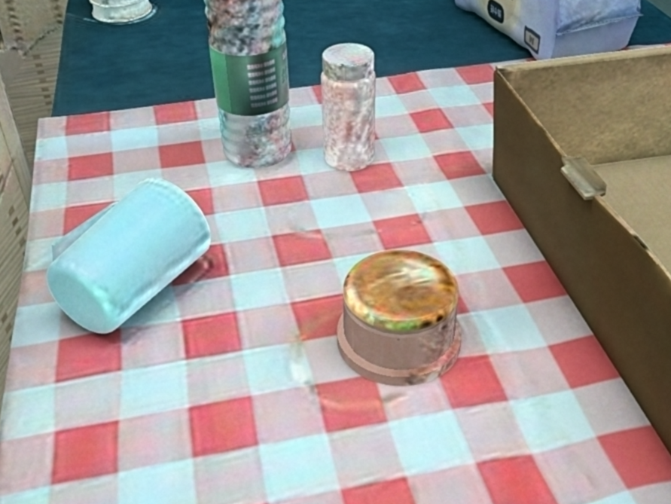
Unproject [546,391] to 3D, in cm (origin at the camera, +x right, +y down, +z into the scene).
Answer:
(13.5, 8.9, 51.7)

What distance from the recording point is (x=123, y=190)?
703mm

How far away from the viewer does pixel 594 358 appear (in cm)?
53.8

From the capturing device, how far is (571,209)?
54.3cm

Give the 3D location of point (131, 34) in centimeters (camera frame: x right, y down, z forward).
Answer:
(-24.5, -26.1, 96.2)

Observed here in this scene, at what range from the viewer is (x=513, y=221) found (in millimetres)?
657

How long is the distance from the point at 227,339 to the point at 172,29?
1.775ft

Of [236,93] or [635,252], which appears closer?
[635,252]

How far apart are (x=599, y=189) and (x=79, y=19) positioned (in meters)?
0.74

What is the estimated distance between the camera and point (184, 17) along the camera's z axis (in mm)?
997

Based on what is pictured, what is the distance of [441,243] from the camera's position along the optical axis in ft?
2.09

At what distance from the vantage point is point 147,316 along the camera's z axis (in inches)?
22.74

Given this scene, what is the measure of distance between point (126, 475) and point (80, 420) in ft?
0.19

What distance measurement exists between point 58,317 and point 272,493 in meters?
0.22

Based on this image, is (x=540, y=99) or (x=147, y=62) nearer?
(x=540, y=99)

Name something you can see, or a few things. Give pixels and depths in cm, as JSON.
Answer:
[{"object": "light blue mug", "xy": [99, 279], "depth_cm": 52.6}, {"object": "cylindrical container", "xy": [349, 119], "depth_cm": 68.3}, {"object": "jar", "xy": [408, 367], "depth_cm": 51.8}, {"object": "bottle", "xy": [244, 103], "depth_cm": 67.8}]

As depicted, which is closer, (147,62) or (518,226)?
(518,226)

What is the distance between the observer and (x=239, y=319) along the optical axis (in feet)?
1.88
